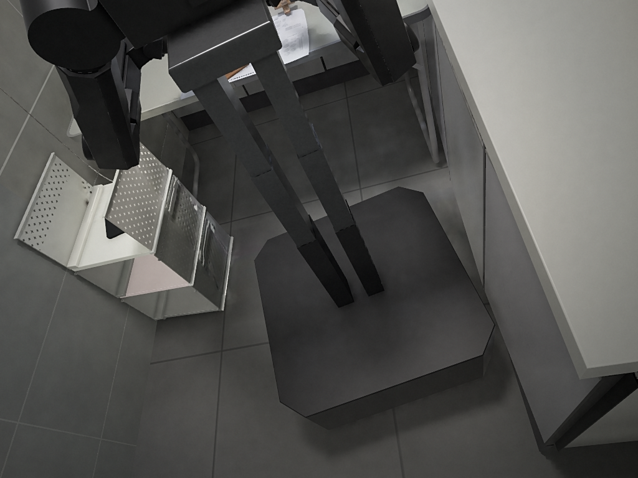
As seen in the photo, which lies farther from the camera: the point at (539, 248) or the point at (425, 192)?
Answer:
the point at (425, 192)
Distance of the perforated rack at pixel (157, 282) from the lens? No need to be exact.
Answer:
1.5 m
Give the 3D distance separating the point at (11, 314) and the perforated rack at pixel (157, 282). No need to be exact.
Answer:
0.4 m
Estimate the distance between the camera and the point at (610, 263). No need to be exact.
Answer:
0.5 m
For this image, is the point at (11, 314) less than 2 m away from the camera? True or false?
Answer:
true
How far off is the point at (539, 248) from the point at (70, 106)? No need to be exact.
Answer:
1.6 m
